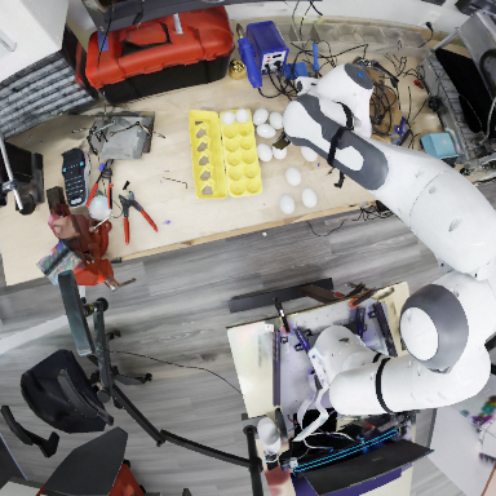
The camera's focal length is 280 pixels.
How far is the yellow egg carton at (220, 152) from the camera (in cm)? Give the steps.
Actual size ~ 20.4 cm
Endpoints: (191, 155), (256, 149)
Size in pixels = sqrt((256 - 191)**2 + (155 - 149)**2) = 65 px
Depth = focal length * actual size / size in pixels = 280 * 20.4 / 65 = 87.9 cm
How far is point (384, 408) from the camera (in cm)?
43.3
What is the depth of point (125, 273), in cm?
175.0
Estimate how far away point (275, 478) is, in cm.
86.7
